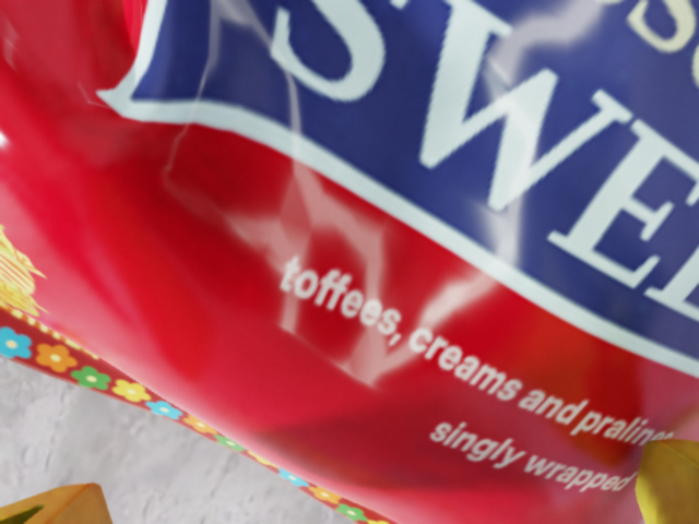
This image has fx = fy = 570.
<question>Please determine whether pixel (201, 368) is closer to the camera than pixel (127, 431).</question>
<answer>yes</answer>
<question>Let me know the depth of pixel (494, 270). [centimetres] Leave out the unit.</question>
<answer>7.6</answer>
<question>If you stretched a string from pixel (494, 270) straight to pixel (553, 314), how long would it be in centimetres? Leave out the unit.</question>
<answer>1.2</answer>
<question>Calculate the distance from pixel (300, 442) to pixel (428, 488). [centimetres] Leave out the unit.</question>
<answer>2.4</answer>
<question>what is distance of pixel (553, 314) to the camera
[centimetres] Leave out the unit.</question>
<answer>7.9</answer>
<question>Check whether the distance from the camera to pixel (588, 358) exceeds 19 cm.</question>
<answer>no</answer>
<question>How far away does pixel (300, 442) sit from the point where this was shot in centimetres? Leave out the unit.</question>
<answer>9.0</answer>
